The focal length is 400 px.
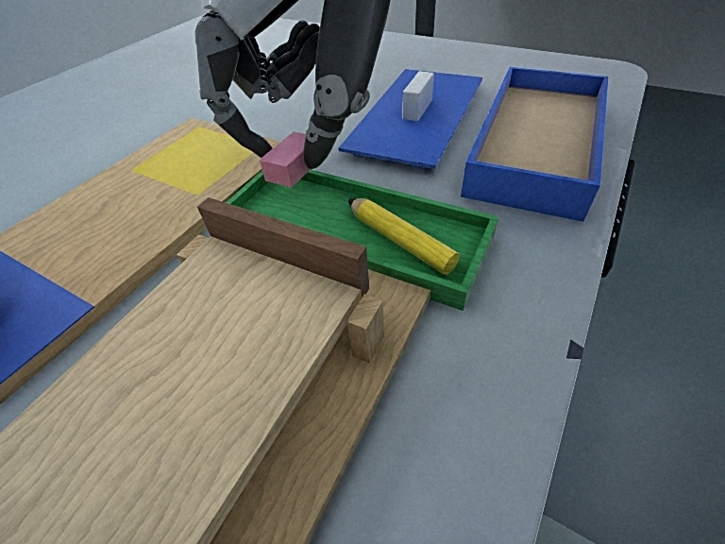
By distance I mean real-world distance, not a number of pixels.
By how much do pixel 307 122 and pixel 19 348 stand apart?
0.26m

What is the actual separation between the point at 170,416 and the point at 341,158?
22.6cm

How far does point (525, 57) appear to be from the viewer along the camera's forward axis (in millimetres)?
417

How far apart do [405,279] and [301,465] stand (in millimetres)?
101

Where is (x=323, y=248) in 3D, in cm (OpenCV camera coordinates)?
(-1.6, -0.9, 16.0)

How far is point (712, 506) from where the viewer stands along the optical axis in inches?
28.19

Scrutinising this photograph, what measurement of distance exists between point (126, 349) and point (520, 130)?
28.8 centimetres

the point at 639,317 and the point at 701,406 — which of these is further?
the point at 639,317

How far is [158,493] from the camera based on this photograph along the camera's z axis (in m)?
0.12

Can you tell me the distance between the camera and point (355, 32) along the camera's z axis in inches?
7.49

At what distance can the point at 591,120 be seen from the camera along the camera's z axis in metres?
0.30

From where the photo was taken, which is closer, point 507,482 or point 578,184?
point 507,482

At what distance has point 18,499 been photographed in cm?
12.1

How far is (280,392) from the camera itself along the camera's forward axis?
5.49 inches

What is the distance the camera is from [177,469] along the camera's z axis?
0.407 feet

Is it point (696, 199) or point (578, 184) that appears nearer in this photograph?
point (578, 184)

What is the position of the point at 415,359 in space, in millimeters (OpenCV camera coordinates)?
(25, 41, 188)
